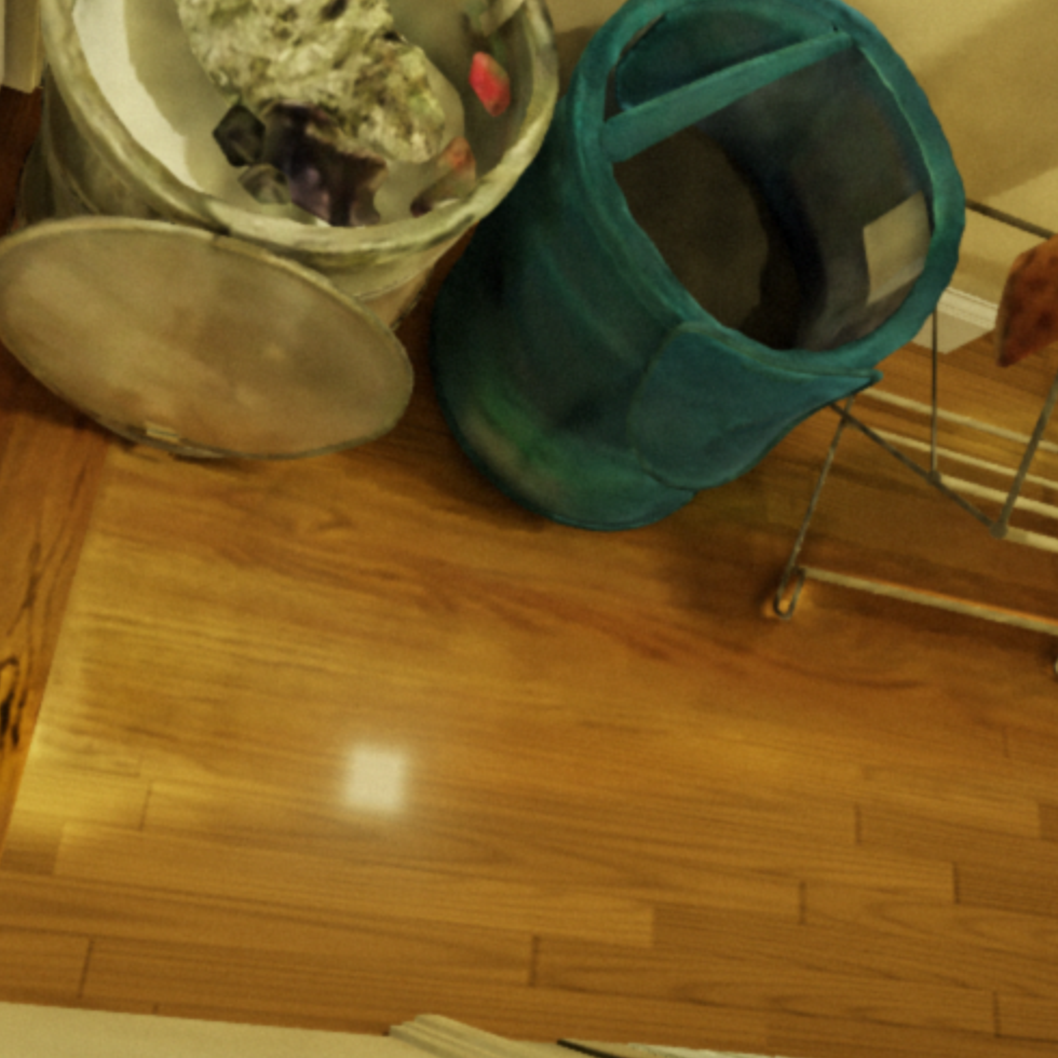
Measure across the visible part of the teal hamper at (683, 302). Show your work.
Actual size ≈ 65.1 cm
Edge pixels: (550, 520), (861, 13)
Apparent size = √((861 − 550)² + (520 − 13)²) = 595 px
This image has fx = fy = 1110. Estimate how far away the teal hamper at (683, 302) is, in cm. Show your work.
Distance from the camera = focal length × actual size ÷ apparent size = 1110 × 65.1 ÷ 595 = 121.4 cm
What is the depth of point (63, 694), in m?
1.122
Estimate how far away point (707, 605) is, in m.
1.454
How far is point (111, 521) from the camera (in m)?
1.194
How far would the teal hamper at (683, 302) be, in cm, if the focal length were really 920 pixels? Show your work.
Distance from the camera = focal length × actual size ÷ apparent size = 920 × 65.1 ÷ 595 = 100.7 cm
